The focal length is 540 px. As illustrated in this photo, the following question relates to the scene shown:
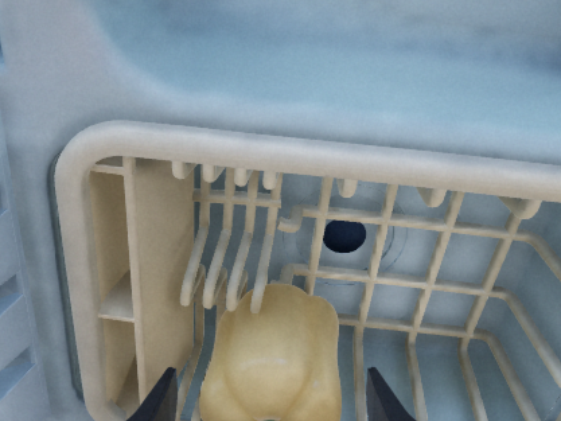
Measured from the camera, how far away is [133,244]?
0.529 ft

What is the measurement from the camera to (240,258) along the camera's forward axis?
192 millimetres

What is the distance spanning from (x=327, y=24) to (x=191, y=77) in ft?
0.182

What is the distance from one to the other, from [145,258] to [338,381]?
0.247 ft

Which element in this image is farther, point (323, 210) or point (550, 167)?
point (323, 210)

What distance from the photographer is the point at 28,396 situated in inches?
7.60

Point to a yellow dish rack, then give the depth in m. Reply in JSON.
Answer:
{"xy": [137, 272], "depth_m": 0.167}

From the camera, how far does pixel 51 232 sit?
0.541 ft

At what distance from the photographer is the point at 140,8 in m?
0.158

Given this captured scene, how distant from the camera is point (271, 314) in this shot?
0.189 metres

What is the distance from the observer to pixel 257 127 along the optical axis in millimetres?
146

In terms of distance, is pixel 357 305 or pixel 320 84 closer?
pixel 320 84

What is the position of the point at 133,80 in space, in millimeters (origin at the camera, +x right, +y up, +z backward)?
(-38, 34, -142)

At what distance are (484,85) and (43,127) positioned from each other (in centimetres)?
12.9

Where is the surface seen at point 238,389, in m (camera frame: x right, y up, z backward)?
(-0.013, -0.057, -0.169)

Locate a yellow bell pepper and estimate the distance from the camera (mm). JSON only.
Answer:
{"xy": [295, 366], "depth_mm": 167}

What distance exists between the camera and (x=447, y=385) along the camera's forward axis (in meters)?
0.238

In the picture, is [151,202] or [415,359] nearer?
[151,202]

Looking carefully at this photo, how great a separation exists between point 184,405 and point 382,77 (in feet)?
0.481
